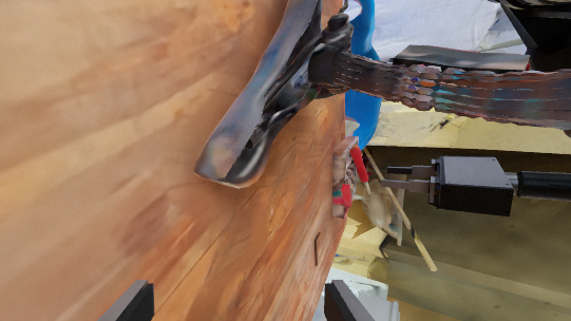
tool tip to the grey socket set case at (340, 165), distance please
17.1 inches
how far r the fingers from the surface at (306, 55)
6.6 inches
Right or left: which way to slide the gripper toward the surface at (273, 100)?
right
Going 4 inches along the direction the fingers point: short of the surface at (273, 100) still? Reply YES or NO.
YES
